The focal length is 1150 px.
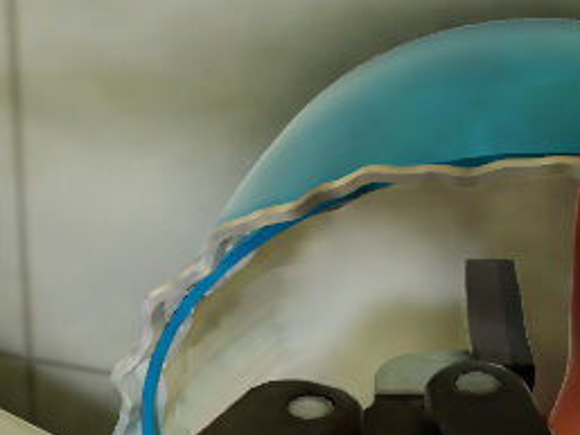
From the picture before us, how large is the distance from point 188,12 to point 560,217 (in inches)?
2.63

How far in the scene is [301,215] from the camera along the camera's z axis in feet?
0.466

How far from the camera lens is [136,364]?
0.161m

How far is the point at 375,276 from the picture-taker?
0.191 m

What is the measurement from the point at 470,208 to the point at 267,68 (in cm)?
4.1

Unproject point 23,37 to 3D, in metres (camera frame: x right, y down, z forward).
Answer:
(-0.043, -0.029, 0.192)

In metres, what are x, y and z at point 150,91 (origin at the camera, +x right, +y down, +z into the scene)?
(-0.023, -0.021, 0.196)

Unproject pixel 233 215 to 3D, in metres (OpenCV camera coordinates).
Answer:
(-0.008, 0.000, 0.161)

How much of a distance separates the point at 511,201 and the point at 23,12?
0.083m

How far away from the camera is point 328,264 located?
0.191m

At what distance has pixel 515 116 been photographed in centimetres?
14.0

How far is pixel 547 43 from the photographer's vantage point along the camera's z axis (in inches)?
6.21

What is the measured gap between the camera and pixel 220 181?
0.206 meters

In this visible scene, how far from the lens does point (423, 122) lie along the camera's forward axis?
144 millimetres

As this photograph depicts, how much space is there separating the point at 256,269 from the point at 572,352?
0.049m

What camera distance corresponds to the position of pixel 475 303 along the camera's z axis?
0.496ft

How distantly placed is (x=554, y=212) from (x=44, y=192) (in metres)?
0.093
